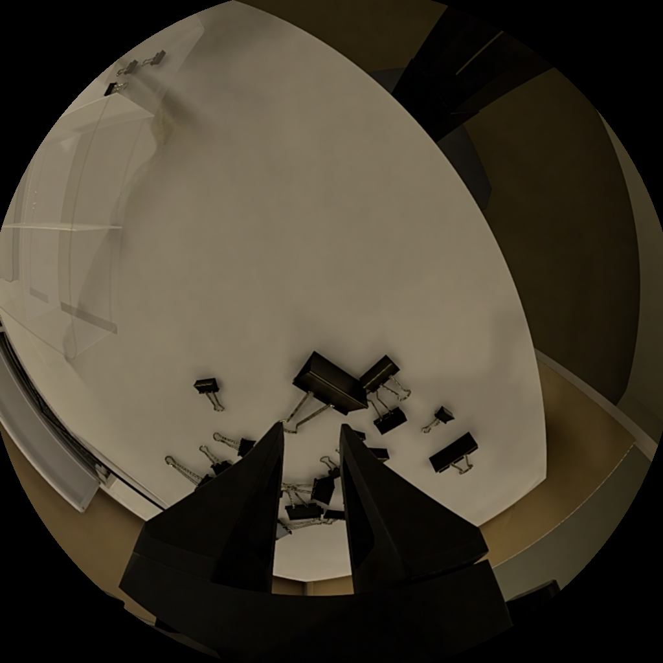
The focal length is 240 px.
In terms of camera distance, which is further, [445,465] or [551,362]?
[551,362]

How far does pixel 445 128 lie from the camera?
0.335 metres

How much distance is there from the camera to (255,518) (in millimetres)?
68

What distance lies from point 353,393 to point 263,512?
105 mm

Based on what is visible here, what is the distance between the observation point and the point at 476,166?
0.577 m

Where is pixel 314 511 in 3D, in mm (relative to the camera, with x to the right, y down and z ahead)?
(-20, 223, 236)

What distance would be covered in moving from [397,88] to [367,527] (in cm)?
67.2

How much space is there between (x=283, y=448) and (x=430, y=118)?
565 millimetres

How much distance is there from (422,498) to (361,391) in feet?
0.417

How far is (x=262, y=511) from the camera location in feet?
0.231

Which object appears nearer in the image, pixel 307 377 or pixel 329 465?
pixel 307 377

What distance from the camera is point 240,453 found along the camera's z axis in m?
0.200

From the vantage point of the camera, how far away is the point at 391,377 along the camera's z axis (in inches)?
6.87

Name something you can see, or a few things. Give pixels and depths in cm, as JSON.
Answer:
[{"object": "extra large black clip", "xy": [329, 384], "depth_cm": 15.1}]

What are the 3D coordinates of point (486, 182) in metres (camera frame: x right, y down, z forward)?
(0.545, -0.522, 0.598)

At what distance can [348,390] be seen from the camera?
160 millimetres

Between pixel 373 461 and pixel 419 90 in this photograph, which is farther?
pixel 419 90

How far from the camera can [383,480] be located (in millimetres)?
55
